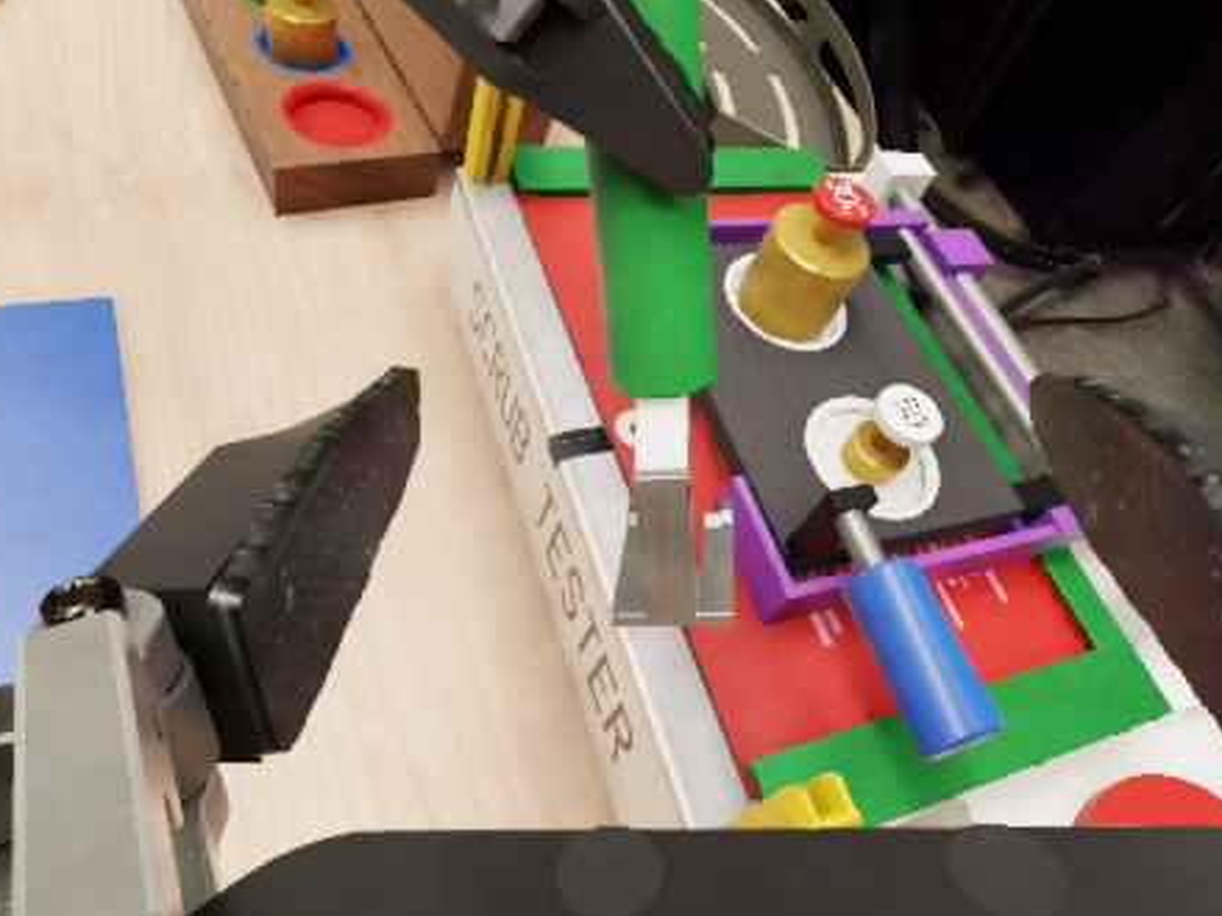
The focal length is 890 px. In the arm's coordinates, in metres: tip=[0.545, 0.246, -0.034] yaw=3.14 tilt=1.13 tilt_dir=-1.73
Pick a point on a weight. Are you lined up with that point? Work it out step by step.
Weight: at (313, 12)
Spot straight below the gripper: (660, 475)
Gap right in the picture ≈ -0.125 m
Gap up in the picture ≈ 0.290 m
Picture right, in the arm's axes = (cos(yaw), sin(yaw)) = (cos(3.14), sin(3.14)) = (-1.000, 0.002)
Picture up, in the arm's axes = (-sin(yaw), cos(yaw)) = (-0.002, -1.000)
Move = gap right * picture right + gap up * picture up = -0.125 * (-1.000, 0.002) + 0.290 * (-0.002, -1.000) = (0.124, -0.290) m
Goal = tip + move = (0.545, 0.246) + (0.124, -0.290) = (0.669, -0.044) m
Length of the move = sqrt(0.124^2 + (-0.290)^2) = 0.315 m
Lined up (within 0.02 m)? 0.315 >= 0.02, so no
